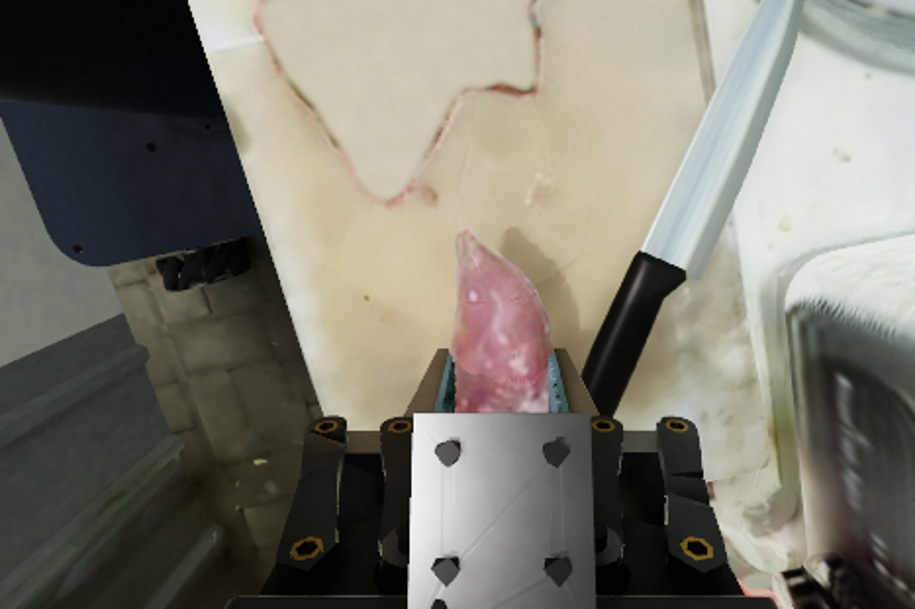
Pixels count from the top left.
Q: Are my fingertips within 0.09 meters of the silver kitchen knife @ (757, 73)?
A: no
